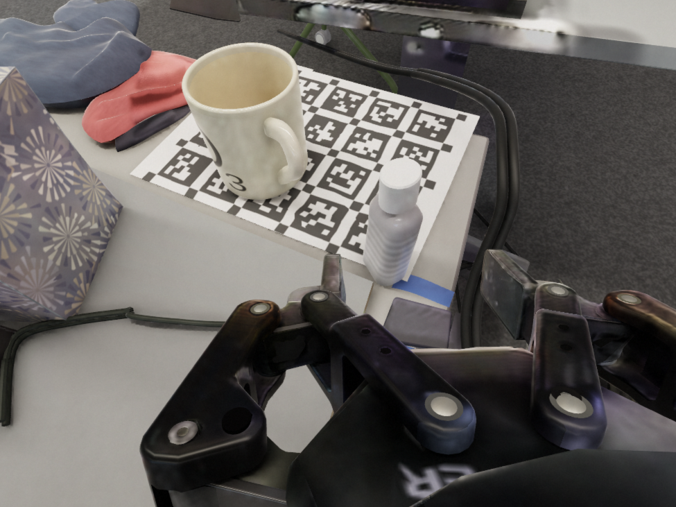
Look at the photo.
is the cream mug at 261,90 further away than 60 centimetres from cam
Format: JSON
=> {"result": false}
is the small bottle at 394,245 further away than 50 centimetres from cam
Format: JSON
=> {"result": false}
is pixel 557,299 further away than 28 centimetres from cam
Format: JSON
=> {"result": false}
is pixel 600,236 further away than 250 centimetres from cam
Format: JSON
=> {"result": false}
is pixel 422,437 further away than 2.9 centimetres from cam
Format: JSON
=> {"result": true}
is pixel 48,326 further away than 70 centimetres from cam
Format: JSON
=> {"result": false}
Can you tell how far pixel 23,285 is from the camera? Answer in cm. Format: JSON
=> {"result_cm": 23.5}
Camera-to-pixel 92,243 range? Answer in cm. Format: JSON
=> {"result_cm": 29.5}
